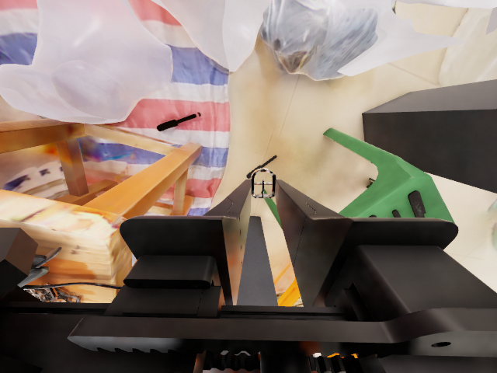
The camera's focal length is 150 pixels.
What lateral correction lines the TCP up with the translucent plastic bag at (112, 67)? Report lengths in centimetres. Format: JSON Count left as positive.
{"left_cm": 27.9}
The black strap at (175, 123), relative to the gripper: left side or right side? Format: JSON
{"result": "left"}
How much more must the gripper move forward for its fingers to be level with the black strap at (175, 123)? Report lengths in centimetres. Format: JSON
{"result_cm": 35.9}
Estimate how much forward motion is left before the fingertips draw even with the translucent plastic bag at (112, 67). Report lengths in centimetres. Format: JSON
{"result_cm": 26.3}
